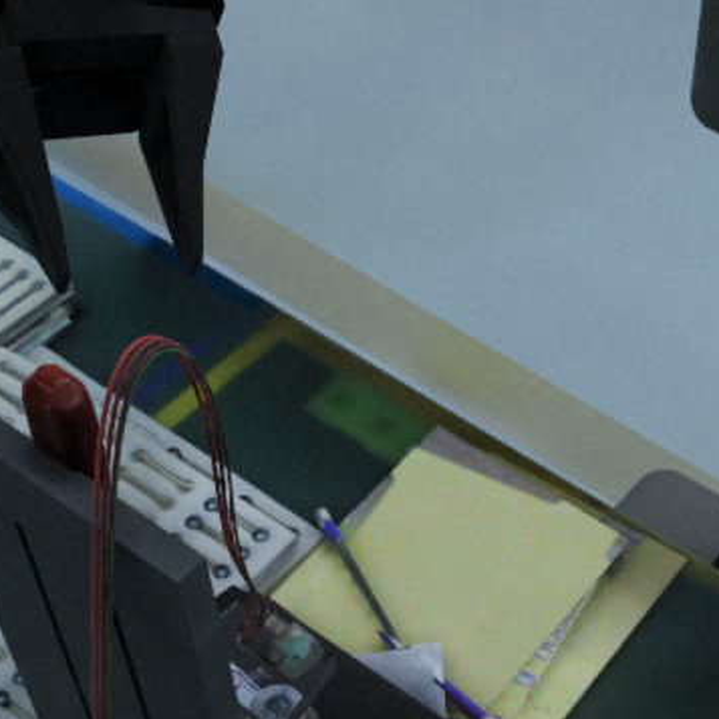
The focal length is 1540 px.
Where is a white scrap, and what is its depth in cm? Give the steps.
Pixel: (421, 691)
Edges: (398, 688), (429, 642)
Apparent span = sqrt((429 - 398)^2 + (688 - 642)^2) = 55 px
Physical span: about 2.8 cm
Distance from the camera = focal length * physical span / apparent span = 1540 * 2.8 / 55 = 78.4 cm
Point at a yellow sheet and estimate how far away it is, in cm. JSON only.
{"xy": [464, 540], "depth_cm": 87.1}
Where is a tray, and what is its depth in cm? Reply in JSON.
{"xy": [53, 317], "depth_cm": 98.2}
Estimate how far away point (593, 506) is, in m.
0.907
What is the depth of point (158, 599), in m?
0.476
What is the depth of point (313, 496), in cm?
90.8
